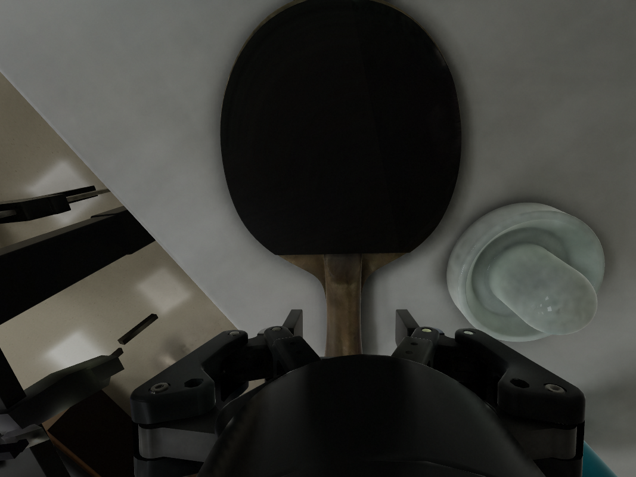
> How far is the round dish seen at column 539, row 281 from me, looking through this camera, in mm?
171 millimetres.
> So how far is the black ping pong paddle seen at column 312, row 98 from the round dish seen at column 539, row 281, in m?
0.173 metres.
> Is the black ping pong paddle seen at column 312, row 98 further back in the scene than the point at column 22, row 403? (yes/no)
No.
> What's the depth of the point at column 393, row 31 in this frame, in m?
0.174 metres.
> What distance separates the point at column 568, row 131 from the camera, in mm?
190 millimetres.
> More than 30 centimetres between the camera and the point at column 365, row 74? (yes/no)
No.
